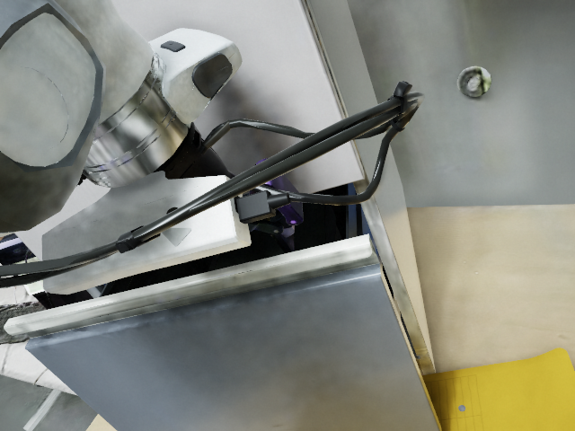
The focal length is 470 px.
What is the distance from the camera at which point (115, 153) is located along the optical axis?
279 mm

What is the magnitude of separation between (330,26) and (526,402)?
47.6cm

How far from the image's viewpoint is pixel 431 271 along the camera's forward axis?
78.2cm

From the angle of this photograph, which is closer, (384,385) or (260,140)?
(260,140)

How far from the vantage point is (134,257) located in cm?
26.8

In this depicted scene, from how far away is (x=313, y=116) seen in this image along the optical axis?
0.399m

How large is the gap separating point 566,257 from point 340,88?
0.496 meters

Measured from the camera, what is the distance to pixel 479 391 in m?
0.583

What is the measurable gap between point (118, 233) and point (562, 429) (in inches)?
20.33

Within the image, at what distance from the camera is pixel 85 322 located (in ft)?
1.571

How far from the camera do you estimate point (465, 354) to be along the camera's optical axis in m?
0.645

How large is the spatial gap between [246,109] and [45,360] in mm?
348

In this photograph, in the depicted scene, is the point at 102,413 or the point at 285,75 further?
the point at 102,413

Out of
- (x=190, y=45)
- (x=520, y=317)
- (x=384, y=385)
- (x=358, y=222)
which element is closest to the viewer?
(x=190, y=45)

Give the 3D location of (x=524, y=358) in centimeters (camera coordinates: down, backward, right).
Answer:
(18.5, -60.9, 30.5)

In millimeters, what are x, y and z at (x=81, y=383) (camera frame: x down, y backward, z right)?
(188, -527, -230)

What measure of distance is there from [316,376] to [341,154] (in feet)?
0.739

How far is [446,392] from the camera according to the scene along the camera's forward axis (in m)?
0.599

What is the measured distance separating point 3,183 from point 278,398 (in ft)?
1.324

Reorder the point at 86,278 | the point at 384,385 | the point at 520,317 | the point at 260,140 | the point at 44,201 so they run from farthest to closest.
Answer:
the point at 520,317, the point at 384,385, the point at 260,140, the point at 86,278, the point at 44,201

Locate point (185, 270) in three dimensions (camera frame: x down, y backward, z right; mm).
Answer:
(89, -760, -164)

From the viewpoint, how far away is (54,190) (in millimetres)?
197

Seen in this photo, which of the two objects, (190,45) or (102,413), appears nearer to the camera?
(190,45)
